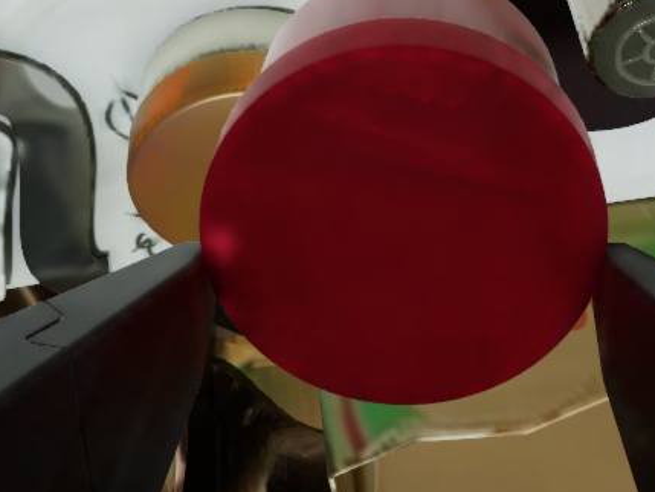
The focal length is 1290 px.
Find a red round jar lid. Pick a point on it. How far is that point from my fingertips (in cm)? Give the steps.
Where the fingertips would meet: at (416, 265), depth ≈ 18.1 cm
Red round jar lid: at (434, 190), depth ≈ 16.8 cm
Forward = object depth - fingertip depth = 16.8 - 18.1 = -1.3 cm
Right of the fingertips ≈ 0.2 cm
Down from the fingertips ≈ -1.1 cm
Straight-line distance = √(forward² + right² + down²) = √((-1.3)² + 0.2² + (-1.1)²) = 1.7 cm
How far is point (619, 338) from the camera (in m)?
0.16
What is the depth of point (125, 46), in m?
0.38
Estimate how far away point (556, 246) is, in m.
0.17
